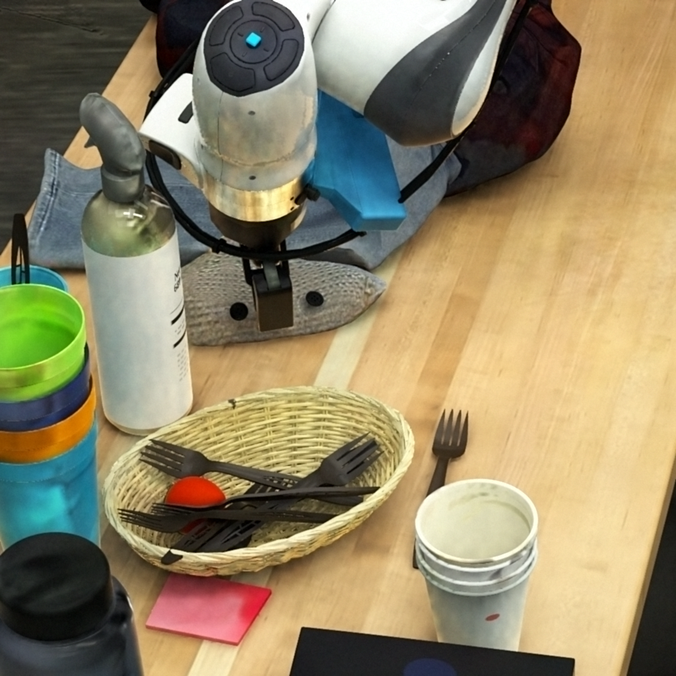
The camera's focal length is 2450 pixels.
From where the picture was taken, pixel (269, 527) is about 179cm away.
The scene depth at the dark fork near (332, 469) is 179cm.
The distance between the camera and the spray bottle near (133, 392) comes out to 186cm.
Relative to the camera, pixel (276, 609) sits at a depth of 173cm.
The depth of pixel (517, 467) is 184cm.
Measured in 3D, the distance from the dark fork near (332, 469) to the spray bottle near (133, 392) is 17cm.
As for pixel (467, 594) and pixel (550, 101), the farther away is pixel (550, 101).
